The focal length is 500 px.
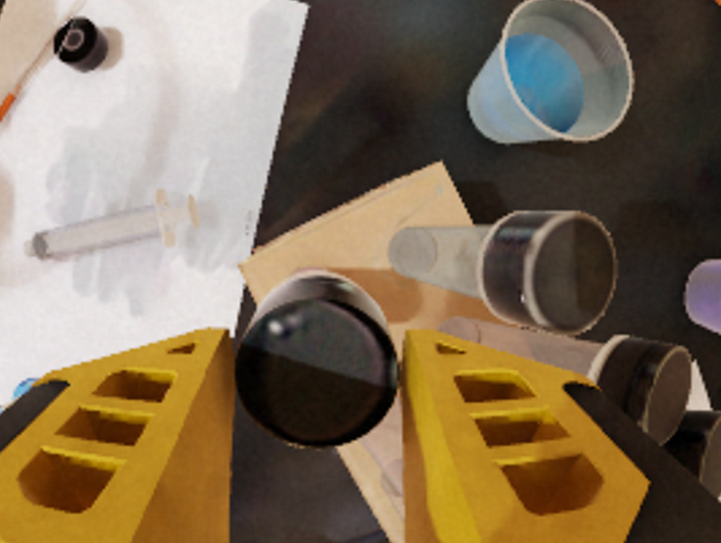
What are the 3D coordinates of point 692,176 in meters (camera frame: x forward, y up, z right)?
(0.297, 0.059, 0.240)

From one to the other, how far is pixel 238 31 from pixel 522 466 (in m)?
0.28

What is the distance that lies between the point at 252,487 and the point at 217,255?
0.484ft

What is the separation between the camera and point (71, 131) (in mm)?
254

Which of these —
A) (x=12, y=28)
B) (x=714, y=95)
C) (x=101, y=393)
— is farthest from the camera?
(x=714, y=95)

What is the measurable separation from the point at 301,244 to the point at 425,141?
11.6cm

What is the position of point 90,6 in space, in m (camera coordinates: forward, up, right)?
(0.246, 0.163, -0.169)

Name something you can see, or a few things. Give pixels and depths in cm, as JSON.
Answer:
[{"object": "black tube cap", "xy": [330, 341], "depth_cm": 8.7}, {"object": "clear plastic syringe", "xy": [95, 230], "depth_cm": 24.5}]

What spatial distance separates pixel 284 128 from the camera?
0.880ft

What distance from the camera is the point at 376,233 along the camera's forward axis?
0.674ft

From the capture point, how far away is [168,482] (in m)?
0.05

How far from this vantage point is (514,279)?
111mm

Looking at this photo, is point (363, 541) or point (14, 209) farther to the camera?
point (363, 541)

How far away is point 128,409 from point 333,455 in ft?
0.82

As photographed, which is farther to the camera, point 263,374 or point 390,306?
point 390,306

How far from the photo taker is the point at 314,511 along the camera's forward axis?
0.29 meters

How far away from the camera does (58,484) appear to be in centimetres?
5.0

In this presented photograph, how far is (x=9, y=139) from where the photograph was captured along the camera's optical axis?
0.820 feet
